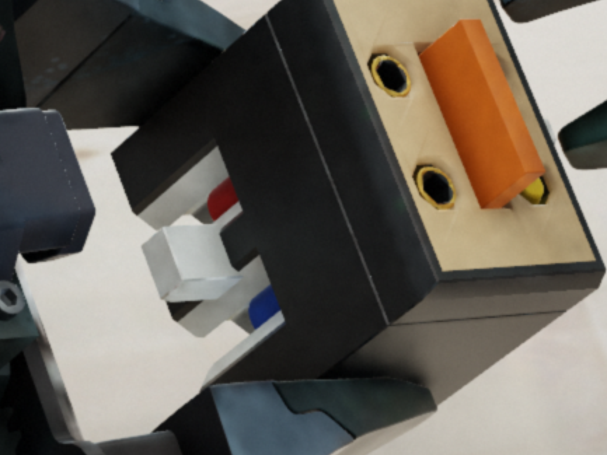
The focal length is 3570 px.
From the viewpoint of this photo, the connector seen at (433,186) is 556 mm away.
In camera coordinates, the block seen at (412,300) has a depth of 544 mm.
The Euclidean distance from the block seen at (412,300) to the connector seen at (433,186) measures 22 mm.
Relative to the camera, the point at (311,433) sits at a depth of 540 mm.
